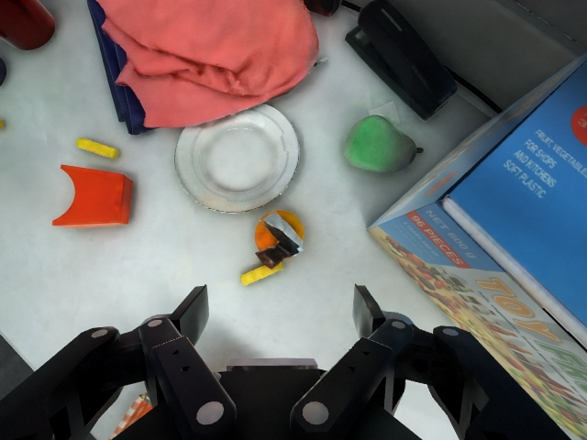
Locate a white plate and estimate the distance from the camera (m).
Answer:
(241,167), 0.334 m

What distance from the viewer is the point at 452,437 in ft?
0.95

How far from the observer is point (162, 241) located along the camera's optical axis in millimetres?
324

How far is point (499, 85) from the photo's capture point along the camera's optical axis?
1.055 feet

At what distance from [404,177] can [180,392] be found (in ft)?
1.11

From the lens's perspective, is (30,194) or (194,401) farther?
(30,194)

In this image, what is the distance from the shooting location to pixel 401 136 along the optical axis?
0.30 m

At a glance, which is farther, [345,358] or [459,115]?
[459,115]

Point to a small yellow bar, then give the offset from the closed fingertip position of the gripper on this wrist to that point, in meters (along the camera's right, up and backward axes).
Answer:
[98,148], offset (-0.244, 0.139, -0.168)

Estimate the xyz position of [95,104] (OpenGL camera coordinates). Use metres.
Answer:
(-0.272, 0.158, -0.354)

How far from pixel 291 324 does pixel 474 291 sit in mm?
192

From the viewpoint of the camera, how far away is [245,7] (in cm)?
29.5

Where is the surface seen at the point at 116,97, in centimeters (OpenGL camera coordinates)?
(-23.9, 16.5, -34.8)

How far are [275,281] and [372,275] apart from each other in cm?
12.0

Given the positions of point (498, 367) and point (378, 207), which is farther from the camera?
point (378, 207)

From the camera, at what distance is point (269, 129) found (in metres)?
0.34

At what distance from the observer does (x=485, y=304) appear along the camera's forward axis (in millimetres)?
211

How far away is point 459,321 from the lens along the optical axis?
0.939 feet

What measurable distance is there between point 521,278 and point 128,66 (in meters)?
0.44
